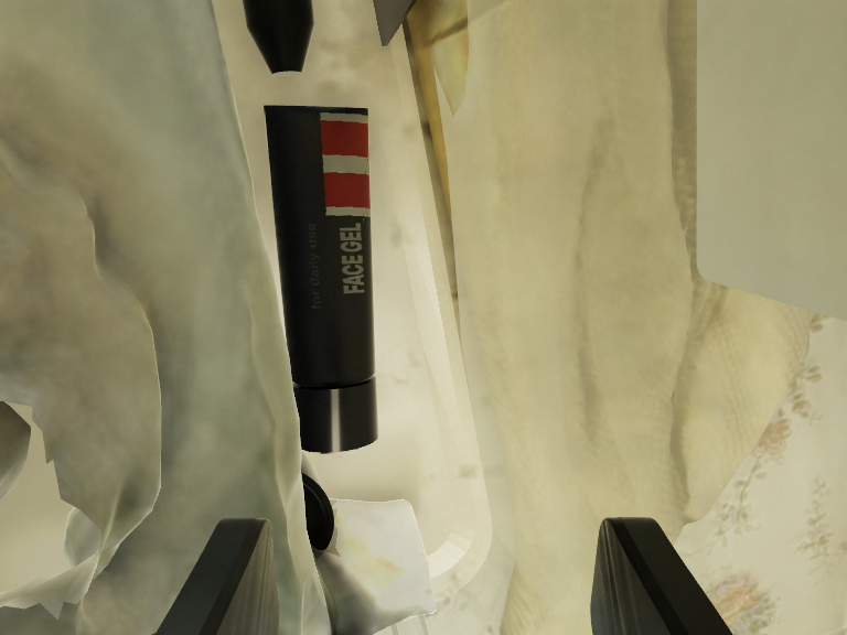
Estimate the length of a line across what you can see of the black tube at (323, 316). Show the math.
Physical size ~ 12.4 cm
Opposite edges: (315, 106), (329, 454)
Size in pixels = sqrt((329 - 315)**2 + (454 - 106)**2) = 348 px
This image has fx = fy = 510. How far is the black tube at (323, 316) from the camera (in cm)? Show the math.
Depth = focal length * physical size / size in pixels = 510 * 12.4 / 348 = 18.2 cm
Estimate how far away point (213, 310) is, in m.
0.11
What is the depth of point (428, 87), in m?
0.19
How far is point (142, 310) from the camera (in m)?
0.10
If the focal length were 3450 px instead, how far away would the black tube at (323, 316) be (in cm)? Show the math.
Depth = focal length * physical size / size in pixels = 3450 * 12.4 / 348 = 122.9 cm
